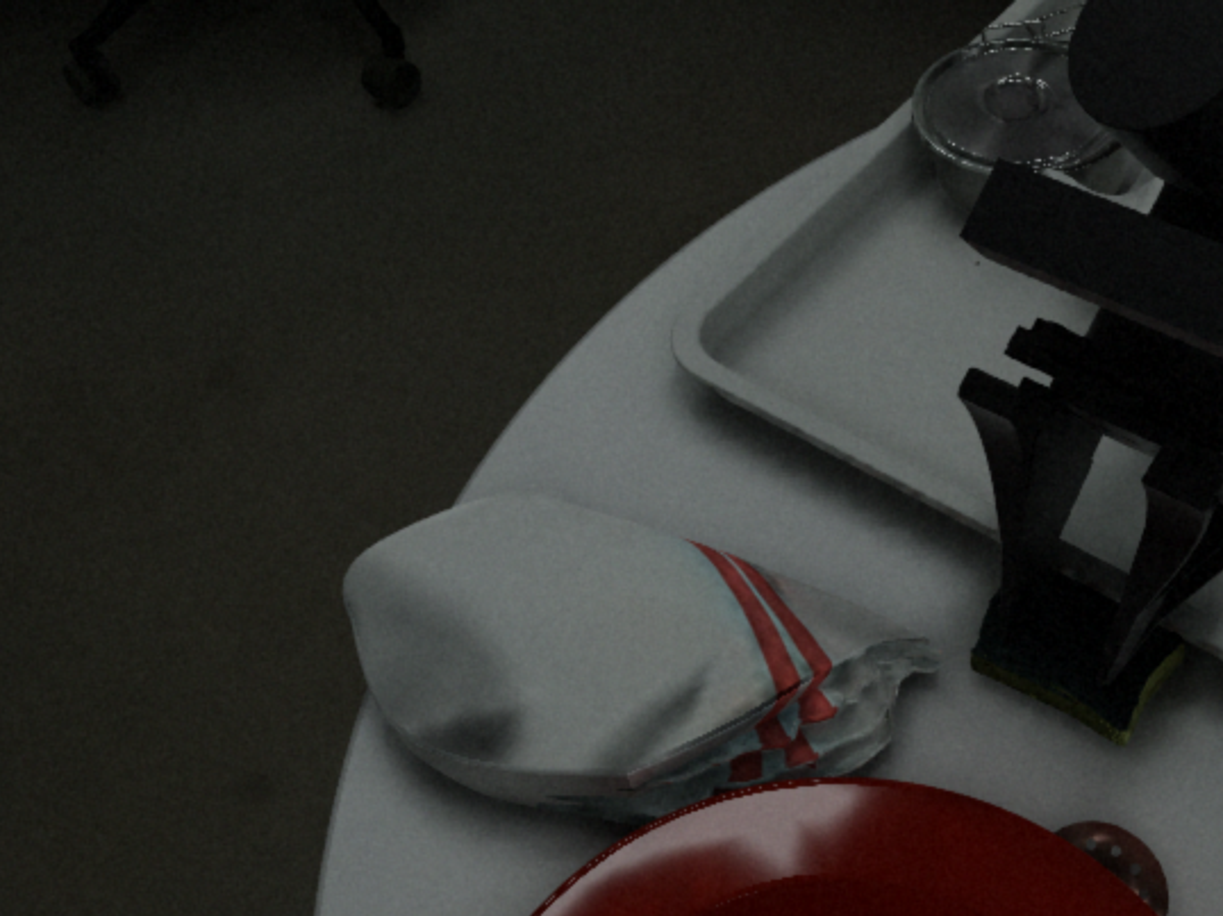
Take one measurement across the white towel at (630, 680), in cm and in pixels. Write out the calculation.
Real size ≈ 21.8 cm
Edges: (343, 591), (874, 756)
Size in the image = √((874 - 343)² + (756 - 591)²) = 556 px
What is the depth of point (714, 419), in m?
0.706
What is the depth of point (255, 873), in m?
1.428
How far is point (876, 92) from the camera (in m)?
1.991
